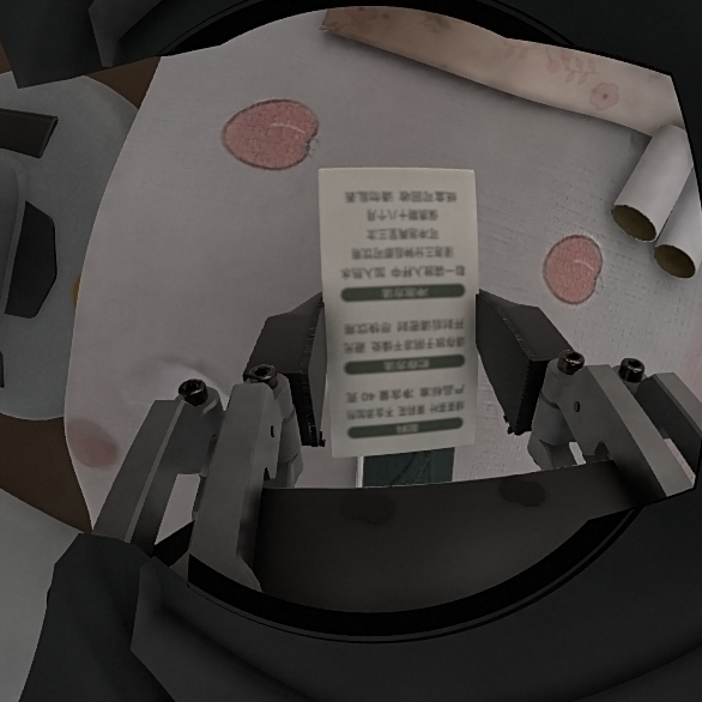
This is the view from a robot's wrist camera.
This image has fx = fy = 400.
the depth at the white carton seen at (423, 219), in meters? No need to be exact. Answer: I'd say 0.11 meters.
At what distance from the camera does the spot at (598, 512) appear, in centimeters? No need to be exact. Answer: Approximately 4 centimeters.
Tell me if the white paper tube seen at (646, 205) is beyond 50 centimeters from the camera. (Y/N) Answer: N
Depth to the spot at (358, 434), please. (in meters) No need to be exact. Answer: The spot at (358, 434) sits about 0.12 meters away.
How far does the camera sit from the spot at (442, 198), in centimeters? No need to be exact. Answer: That's 11 centimeters.
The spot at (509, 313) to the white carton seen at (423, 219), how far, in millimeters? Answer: It's about 37 millimeters.
